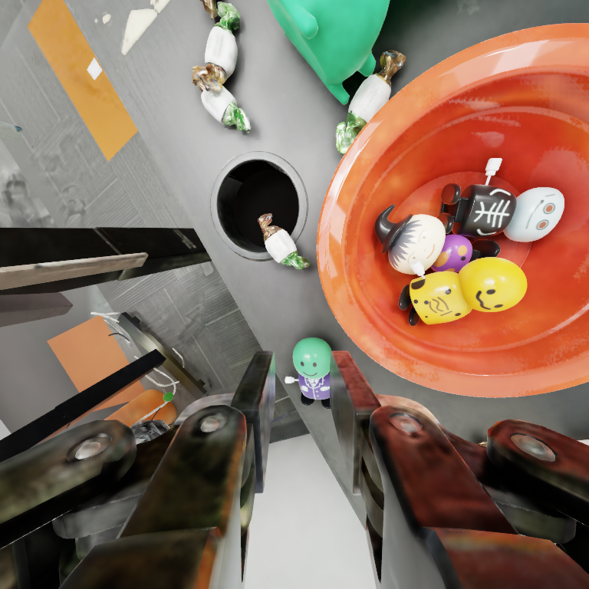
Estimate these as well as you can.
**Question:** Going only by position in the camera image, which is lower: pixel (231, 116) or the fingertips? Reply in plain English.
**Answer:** In the camera image, the fingertips appear lower than pixel (231, 116).

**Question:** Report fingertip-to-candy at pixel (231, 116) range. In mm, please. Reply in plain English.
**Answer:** The Euclidean distance from the gripper fingertips to the candy at pixel (231, 116) is 190 mm.

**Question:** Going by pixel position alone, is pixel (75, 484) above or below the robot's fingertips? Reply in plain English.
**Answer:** Pixel (75, 484) appears below the robot's fingertips in the frame.

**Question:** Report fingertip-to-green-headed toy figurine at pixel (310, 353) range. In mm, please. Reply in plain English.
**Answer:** The Euclidean distance from the gripper fingertips to the green-headed toy figurine at pixel (310, 353) is 97 mm.

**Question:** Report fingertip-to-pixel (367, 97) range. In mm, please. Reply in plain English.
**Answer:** The Euclidean distance from the gripper fingertips to pixel (367, 97) is 170 mm.

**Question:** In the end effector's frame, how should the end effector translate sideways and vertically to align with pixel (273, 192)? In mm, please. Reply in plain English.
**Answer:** The in-plane displacement from the gripper axis to pixel (273, 192) amounts to 23 mm left and 111 mm up.

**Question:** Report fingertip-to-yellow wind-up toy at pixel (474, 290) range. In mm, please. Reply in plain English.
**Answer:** The Euclidean distance from the gripper fingertips to the yellow wind-up toy at pixel (474, 290) is 105 mm.

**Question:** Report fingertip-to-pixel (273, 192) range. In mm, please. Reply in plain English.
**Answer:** The Euclidean distance from the gripper fingertips to pixel (273, 192) is 183 mm.

